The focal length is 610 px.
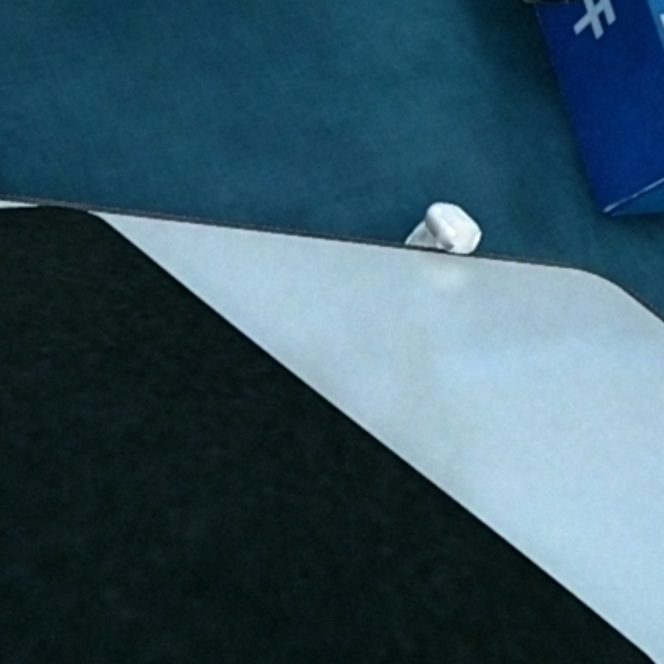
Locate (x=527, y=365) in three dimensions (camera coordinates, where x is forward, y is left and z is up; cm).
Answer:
(14.1, -4.3, -0.8)

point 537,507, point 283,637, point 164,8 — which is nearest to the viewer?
point 283,637

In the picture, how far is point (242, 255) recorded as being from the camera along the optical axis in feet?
0.50

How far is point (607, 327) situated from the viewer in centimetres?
17.0

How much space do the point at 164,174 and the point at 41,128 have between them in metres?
0.04

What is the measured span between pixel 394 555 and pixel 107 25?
0.21m

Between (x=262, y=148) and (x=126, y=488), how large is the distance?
17.4 cm

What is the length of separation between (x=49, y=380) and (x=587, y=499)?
3.46 inches

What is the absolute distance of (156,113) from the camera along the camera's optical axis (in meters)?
0.20

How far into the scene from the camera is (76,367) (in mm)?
69

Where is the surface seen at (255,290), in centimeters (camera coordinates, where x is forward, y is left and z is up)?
(13.8, 1.8, 1.0)

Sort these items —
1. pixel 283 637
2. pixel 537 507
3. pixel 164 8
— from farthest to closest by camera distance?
pixel 164 8, pixel 537 507, pixel 283 637

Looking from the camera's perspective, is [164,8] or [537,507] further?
[164,8]

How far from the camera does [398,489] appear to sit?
66mm

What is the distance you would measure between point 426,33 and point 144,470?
24.2 centimetres

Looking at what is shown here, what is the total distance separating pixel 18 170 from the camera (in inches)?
7.04

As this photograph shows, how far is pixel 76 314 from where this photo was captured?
0.08m

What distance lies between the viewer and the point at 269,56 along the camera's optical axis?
22.1 cm

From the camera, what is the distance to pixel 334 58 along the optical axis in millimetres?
232

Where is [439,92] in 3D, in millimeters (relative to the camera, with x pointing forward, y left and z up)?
(246, -42, 95)

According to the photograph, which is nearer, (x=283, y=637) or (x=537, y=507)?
(x=283, y=637)

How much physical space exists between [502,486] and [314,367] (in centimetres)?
4.0

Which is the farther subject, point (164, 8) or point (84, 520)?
point (164, 8)
